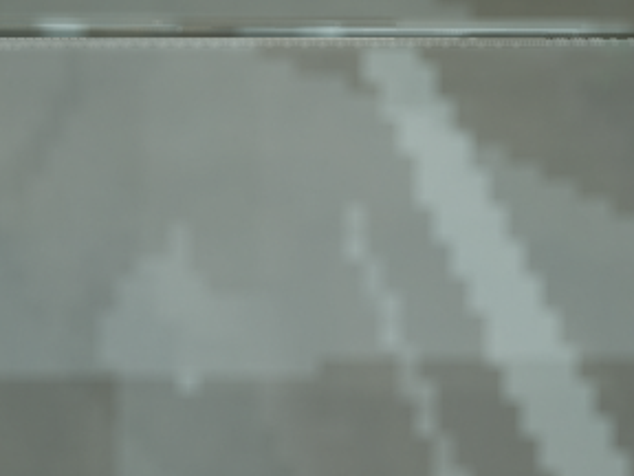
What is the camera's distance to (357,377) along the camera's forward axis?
0.282 m

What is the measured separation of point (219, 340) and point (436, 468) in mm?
46

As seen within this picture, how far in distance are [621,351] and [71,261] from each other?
10.1 centimetres

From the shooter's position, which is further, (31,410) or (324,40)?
(324,40)

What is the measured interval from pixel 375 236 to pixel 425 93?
0.047 meters

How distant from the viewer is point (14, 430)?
270 millimetres

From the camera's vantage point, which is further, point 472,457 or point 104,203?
point 104,203

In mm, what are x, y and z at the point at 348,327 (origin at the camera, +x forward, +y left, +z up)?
(291, -6, -16)

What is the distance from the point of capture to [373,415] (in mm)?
275

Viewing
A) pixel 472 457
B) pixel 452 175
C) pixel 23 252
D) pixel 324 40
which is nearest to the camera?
pixel 472 457

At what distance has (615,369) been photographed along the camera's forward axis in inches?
11.23

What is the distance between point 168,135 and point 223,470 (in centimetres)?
8.8

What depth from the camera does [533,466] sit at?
268mm

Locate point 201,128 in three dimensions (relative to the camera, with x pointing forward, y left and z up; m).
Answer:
(0.332, 0.023, 0.022)

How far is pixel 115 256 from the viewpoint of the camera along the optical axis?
30.3cm

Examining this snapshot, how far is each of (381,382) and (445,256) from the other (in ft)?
0.113

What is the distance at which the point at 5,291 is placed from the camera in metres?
0.295

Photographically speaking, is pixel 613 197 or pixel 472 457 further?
pixel 613 197

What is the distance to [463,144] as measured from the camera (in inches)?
13.00

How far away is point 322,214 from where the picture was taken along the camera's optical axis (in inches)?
12.32

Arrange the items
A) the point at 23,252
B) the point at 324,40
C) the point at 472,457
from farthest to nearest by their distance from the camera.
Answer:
the point at 324,40, the point at 23,252, the point at 472,457

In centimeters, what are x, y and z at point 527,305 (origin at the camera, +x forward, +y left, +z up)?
(29.6, -3.8, -1.2)

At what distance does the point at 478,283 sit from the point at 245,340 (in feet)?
0.148
